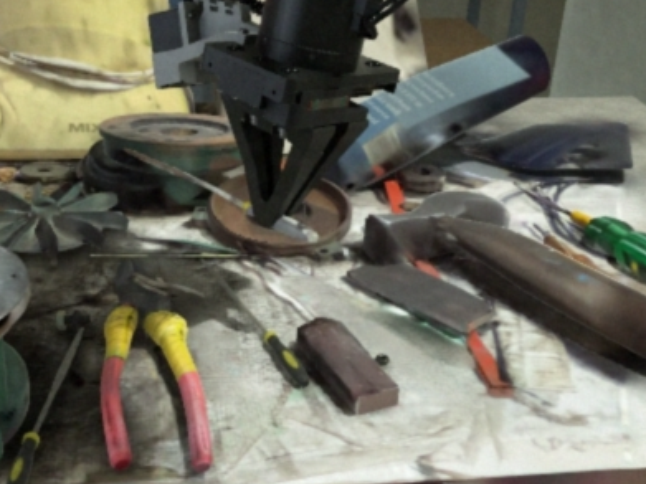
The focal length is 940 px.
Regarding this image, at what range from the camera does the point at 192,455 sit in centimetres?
45.2

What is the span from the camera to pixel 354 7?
19.13 inches

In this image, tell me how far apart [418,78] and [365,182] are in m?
0.095

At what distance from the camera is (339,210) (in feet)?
2.338

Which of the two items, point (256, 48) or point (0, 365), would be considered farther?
point (256, 48)

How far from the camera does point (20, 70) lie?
2.506 ft

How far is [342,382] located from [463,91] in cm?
34.0

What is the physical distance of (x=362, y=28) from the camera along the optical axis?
49.1 centimetres

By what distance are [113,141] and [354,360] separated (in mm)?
274

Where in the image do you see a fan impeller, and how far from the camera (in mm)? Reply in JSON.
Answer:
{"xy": [60, 233], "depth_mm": 655}

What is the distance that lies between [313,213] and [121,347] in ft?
0.750

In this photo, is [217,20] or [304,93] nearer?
[304,93]

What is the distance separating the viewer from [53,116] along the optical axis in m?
0.764

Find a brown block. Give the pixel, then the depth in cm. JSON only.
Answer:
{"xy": [334, 342], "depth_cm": 54.2}

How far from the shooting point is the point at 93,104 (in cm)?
77.1

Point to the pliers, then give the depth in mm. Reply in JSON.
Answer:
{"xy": [154, 327], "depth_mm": 542}

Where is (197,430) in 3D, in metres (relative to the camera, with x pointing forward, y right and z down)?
(0.464, -0.062, 0.094)

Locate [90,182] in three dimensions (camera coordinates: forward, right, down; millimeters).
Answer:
(716, -179, -46)

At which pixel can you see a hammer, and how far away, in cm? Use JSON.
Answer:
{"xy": [423, 235], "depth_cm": 65.1}

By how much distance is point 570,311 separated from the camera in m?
0.585

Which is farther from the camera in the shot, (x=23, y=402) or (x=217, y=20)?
(x=217, y=20)
